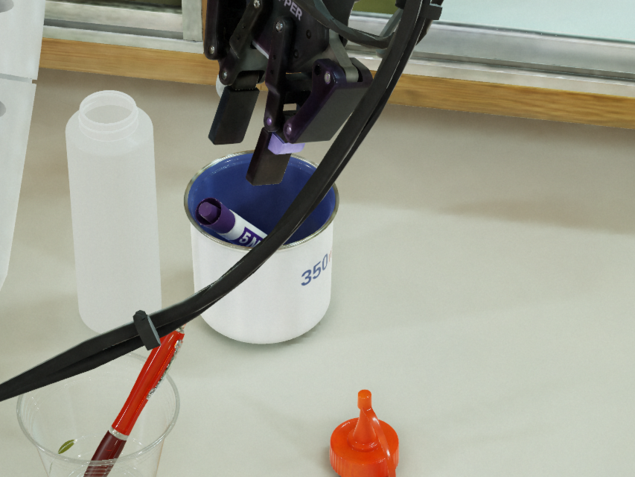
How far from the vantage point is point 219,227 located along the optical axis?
65.46 inches

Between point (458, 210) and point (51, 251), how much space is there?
27.4 cm

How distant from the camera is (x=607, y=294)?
1750 millimetres

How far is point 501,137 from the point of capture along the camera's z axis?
6.138 ft

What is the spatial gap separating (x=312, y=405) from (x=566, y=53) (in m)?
0.285

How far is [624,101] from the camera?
1.740m

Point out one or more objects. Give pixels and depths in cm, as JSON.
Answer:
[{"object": "red cap", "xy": [367, 457], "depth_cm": 161.5}, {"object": "white bottle", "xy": [127, 270], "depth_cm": 167.7}, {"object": "red pen", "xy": [158, 359], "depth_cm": 157.2}]

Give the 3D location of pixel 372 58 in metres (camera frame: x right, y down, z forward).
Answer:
(0.036, -0.117, 1.754)

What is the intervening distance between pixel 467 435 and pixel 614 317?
14.6cm

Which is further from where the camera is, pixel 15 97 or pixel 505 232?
pixel 505 232

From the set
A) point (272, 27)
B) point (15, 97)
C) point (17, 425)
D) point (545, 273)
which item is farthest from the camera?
point (545, 273)

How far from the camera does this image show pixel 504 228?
1798 mm

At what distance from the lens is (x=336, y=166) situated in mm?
996

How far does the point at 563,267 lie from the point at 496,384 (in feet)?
0.393

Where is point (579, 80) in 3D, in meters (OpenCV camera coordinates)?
(0.168, -0.101, 1.736)

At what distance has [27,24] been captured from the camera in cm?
91.2

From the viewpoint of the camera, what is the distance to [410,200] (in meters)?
1.820

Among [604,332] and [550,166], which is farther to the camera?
[550,166]
